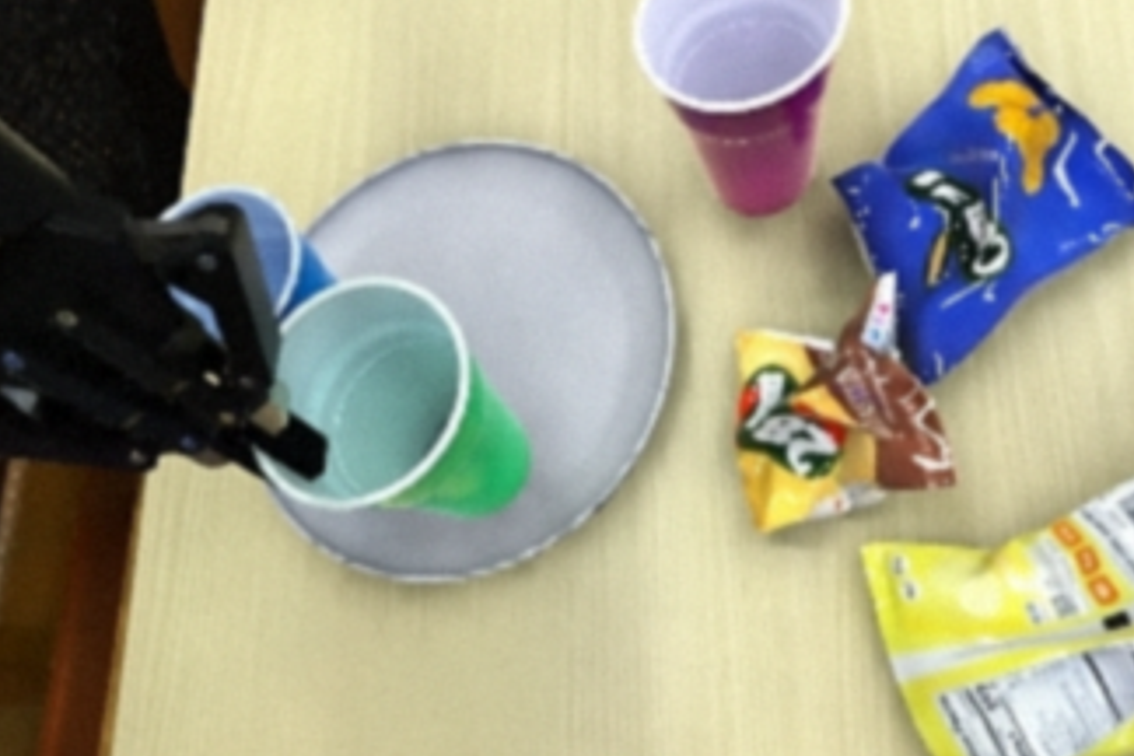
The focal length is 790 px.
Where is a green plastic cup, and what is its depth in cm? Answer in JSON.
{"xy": [400, 344], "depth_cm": 35.1}
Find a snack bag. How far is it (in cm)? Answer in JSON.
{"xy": [866, 435], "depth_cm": 35.1}
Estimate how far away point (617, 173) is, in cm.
47.1
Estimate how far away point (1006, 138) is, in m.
0.366
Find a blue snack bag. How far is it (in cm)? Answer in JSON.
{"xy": [992, 141], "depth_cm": 36.9}
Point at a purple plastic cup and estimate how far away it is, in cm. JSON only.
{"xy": [754, 131], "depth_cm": 34.9}
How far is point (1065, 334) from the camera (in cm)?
39.1
